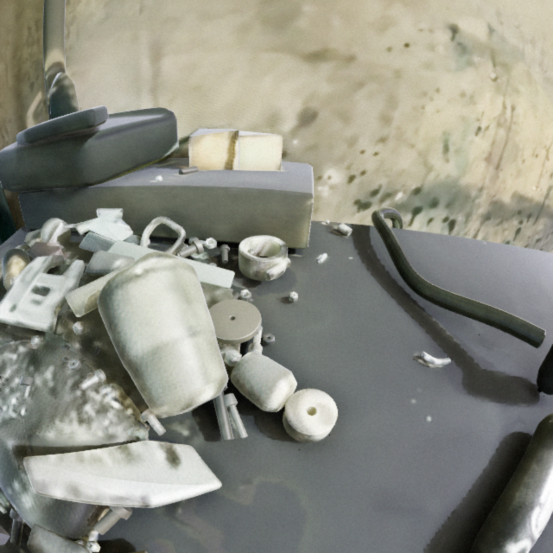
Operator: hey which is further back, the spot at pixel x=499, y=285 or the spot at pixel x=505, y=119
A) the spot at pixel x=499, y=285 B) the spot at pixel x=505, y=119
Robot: B
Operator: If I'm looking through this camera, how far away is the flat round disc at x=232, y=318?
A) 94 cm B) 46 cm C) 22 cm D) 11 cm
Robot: D
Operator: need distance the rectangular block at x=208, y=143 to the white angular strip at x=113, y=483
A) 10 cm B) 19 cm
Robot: B
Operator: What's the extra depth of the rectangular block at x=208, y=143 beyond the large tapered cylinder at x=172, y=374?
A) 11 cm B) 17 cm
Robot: A
